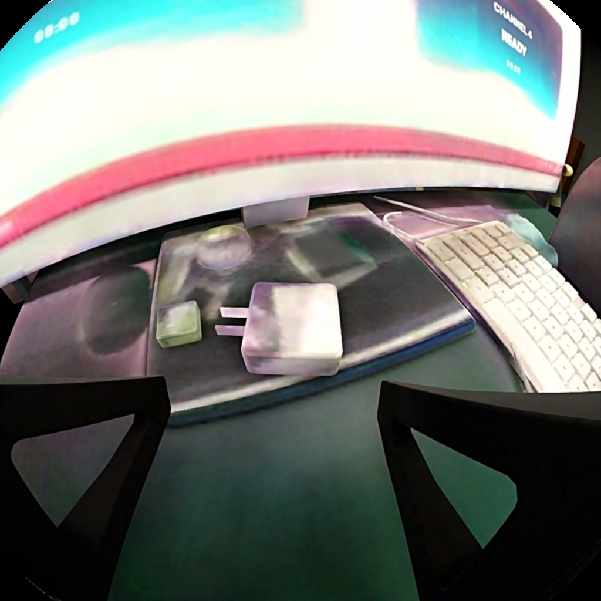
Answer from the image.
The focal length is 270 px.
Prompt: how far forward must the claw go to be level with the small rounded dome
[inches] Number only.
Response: 4.0

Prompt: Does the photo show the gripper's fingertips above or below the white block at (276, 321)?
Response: below

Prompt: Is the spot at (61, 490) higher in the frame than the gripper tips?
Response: no

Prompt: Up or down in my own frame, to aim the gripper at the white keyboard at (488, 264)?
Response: up

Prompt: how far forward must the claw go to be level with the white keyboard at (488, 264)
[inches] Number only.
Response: 4.4

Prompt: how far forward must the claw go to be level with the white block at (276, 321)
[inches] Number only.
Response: 1.9

